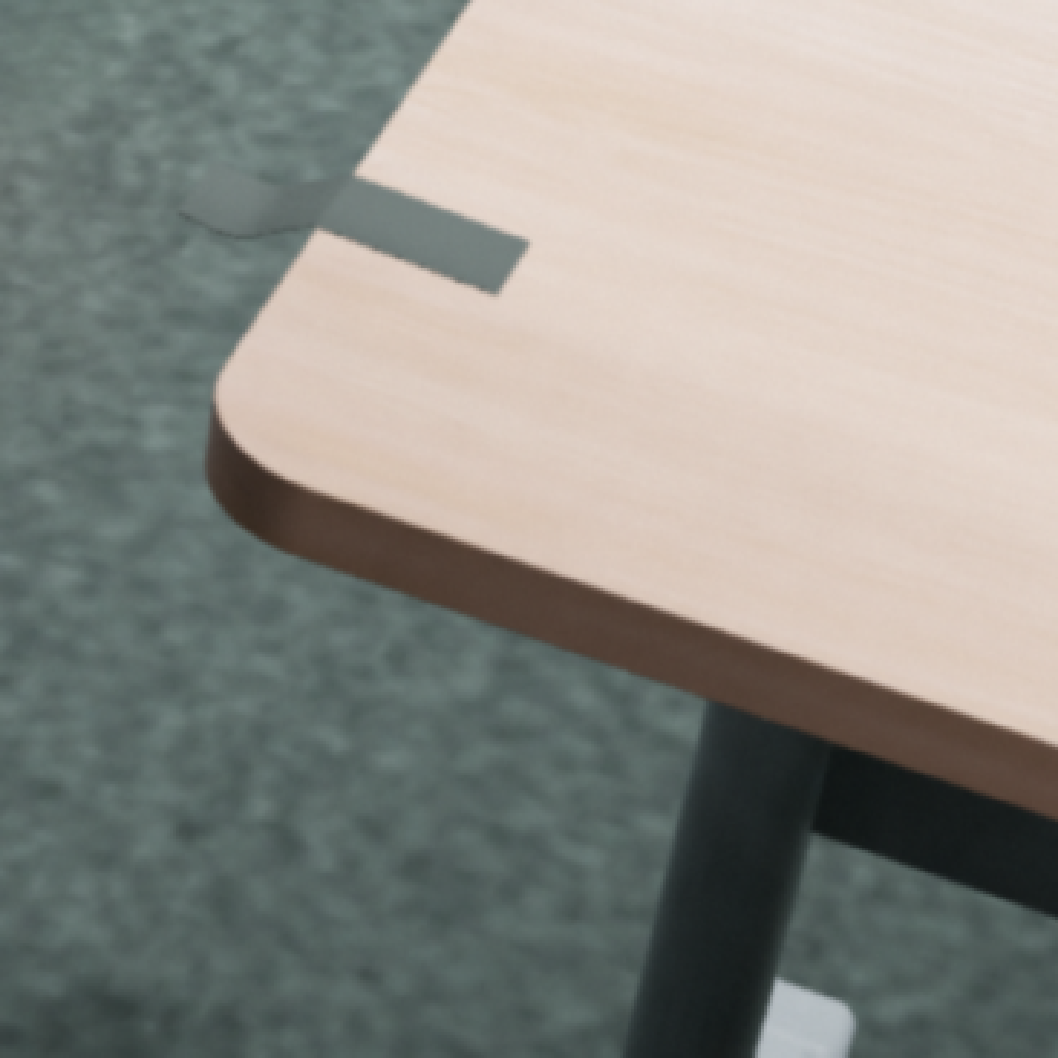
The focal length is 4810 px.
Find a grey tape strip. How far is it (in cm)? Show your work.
Pixel: (416, 232)
Edges: (196, 184), (521, 257)
Size in the image = √((521 − 196)² + (257 − 184)²) = 333 px
True size ≈ 6.6 cm
Distance from the camera = focal length × true size / size in the image = 4810 × 6.6 / 333 = 95.3 cm
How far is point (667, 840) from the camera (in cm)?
175.4
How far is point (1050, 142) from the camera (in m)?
0.977
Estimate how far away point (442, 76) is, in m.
0.967
